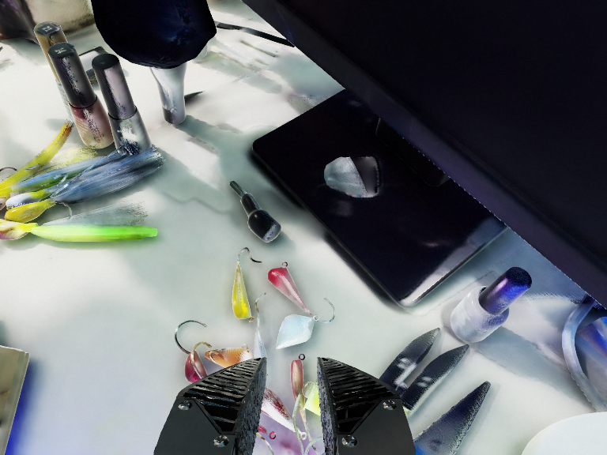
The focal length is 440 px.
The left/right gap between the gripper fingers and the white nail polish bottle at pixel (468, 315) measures 0.114 meters to the right.
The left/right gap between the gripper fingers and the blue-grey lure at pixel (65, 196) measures 0.180 meters to the left.
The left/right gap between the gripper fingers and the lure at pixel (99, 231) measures 0.146 meters to the left.
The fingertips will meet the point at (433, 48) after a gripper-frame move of 0.079 meters to the right, 0.157 meters up and 0.070 meters forward.
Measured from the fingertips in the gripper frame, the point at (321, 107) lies 0.022 meters to the right, 0.138 meters up and 0.231 meters forward.
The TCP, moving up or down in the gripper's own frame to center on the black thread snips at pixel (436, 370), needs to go 0.045 meters down.
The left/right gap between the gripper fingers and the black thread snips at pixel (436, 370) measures 0.094 meters to the right.
